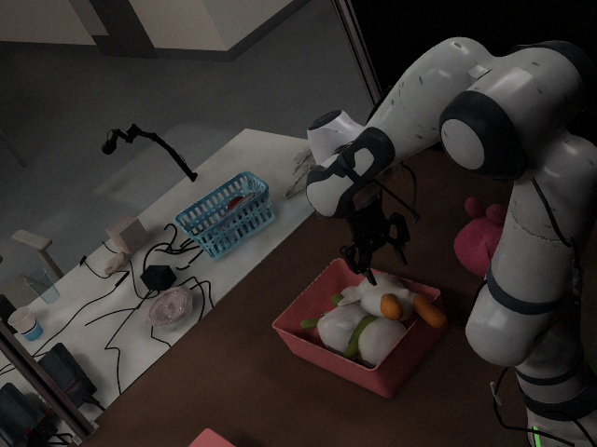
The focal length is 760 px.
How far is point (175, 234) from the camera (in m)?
2.40
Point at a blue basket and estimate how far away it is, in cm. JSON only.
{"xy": [217, 249], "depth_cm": 225.7}
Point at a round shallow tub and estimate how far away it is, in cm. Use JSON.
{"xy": [172, 312], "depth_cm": 203.5}
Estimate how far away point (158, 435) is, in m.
1.73
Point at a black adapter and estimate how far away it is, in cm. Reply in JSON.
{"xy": [154, 277], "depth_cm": 217.3}
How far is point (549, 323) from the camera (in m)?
1.06
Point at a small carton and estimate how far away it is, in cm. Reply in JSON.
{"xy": [126, 240], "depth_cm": 240.4}
